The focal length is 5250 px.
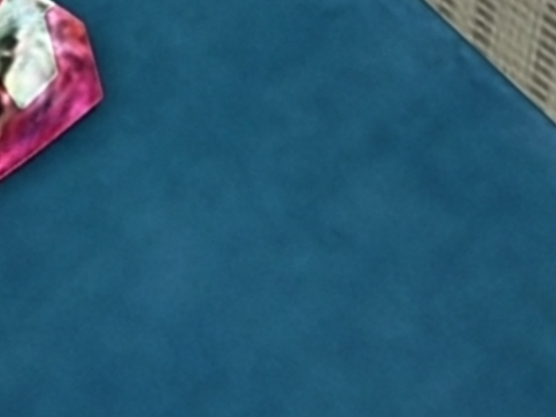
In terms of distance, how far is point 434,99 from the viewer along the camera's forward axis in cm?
193.7

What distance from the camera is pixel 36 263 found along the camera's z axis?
6.226 feet

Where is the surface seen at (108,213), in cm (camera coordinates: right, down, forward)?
(-6.2, 0.2, 190.9)

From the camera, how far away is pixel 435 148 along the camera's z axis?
1.927 m

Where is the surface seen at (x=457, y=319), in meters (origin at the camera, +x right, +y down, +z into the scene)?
(0.064, 0.040, 1.891)

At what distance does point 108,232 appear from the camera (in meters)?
1.905

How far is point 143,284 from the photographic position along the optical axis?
1895 millimetres

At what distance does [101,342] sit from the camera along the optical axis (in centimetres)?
188.2

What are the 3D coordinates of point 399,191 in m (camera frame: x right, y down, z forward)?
(0.044, -0.006, 1.917)

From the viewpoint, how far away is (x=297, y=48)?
194.7cm

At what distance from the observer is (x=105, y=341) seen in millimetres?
1882

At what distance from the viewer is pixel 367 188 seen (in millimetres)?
1918
